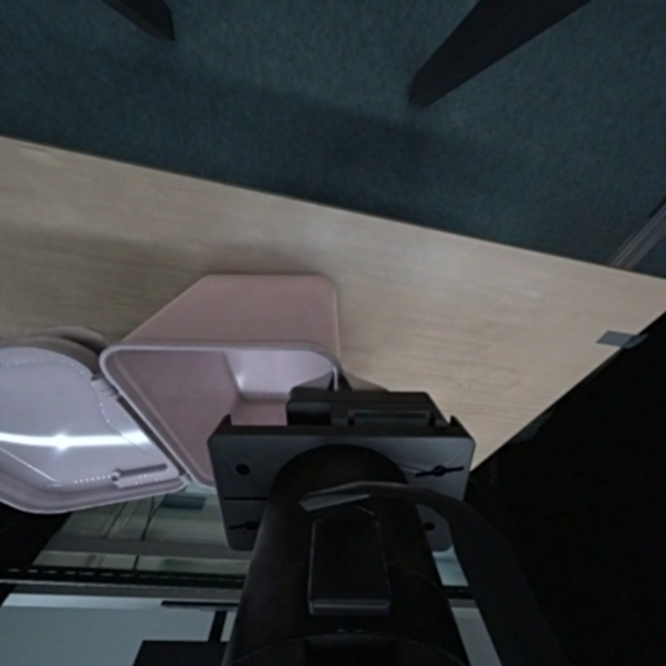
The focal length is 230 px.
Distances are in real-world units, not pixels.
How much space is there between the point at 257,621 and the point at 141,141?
99.3 cm

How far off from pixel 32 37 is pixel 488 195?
1232 mm

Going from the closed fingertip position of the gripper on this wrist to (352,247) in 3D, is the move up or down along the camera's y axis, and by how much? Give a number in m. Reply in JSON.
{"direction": "up", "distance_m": 0.121}

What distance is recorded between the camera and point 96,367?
6.18 inches

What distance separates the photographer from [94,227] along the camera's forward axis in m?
0.213

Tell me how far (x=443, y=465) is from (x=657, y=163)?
119.8 cm

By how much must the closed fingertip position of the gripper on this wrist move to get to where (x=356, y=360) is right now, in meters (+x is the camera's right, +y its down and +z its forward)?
(0.029, 0.000, 0.123)

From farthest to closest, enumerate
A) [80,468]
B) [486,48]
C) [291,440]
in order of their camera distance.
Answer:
[486,48] → [80,468] → [291,440]

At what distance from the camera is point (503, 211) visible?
735 millimetres

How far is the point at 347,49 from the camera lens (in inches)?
21.19

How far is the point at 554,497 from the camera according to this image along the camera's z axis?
123.9 centimetres

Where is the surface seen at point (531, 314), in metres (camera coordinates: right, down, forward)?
(0.232, -0.022, 0.265)

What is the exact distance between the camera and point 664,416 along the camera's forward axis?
89.7 cm

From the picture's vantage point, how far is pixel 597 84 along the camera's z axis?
56.8 centimetres

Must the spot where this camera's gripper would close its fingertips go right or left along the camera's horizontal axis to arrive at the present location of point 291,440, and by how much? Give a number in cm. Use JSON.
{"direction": "left", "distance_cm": 1.9}

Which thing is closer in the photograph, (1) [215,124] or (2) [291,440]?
(2) [291,440]

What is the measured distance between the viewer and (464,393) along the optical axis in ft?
1.148

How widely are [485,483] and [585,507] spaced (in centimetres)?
39.8

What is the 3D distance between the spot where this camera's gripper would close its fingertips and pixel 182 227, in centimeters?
20.0

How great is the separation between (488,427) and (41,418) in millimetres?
574

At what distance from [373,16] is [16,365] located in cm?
87.0

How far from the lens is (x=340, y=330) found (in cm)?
28.1

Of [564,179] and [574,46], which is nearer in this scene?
[574,46]

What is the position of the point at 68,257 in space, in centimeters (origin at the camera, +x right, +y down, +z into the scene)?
(-26.7, -7.7, 23.0)

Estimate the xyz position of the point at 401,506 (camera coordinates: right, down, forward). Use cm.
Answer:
(2.0, 5.2, 6.8)

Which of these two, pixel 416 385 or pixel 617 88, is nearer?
pixel 416 385

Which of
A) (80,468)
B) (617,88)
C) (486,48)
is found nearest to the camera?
(80,468)
